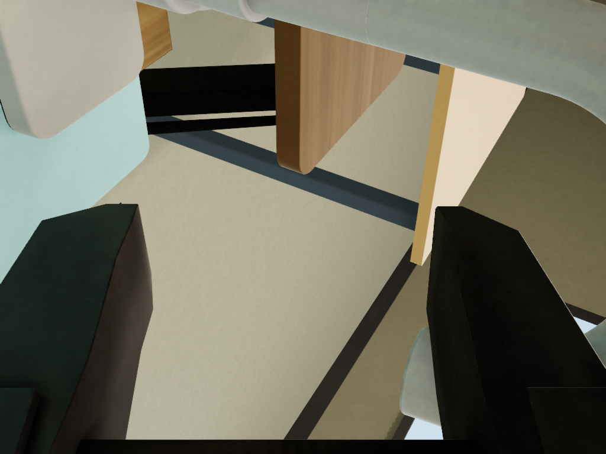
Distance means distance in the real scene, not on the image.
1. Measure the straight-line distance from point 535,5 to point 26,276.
103 millimeters
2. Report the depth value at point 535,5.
It's about 136 millimeters away.
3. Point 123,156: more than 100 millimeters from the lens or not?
yes
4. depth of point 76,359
It's roughly 92 millimeters from the lens.
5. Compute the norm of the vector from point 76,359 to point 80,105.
Somewhere around 136 millimeters.
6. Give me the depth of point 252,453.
Maybe 92 millimeters.
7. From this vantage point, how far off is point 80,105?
I'd estimate 212 millimeters.
